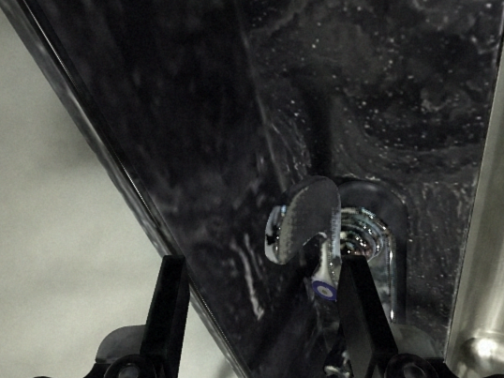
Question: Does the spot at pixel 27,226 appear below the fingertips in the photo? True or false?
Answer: False.

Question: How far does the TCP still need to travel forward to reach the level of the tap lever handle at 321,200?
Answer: Around 2.2 cm forward.

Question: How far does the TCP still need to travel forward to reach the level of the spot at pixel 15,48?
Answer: Around 3.9 cm forward.

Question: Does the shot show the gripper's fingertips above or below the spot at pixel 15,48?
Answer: In the shot, the gripper's fingertips are below the spot at pixel 15,48.

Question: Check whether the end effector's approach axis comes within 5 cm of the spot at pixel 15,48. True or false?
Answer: False.

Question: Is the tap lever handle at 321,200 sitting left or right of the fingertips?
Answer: Right!

